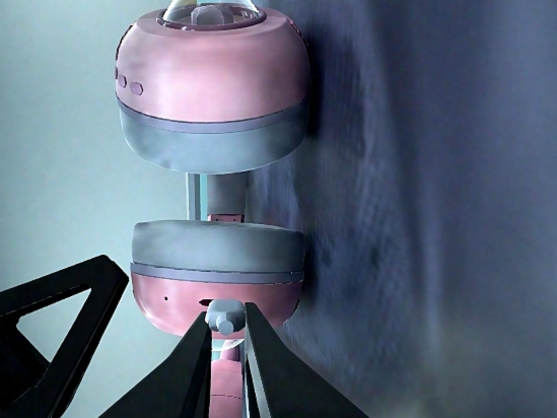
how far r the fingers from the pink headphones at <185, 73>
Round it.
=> 3 inches.
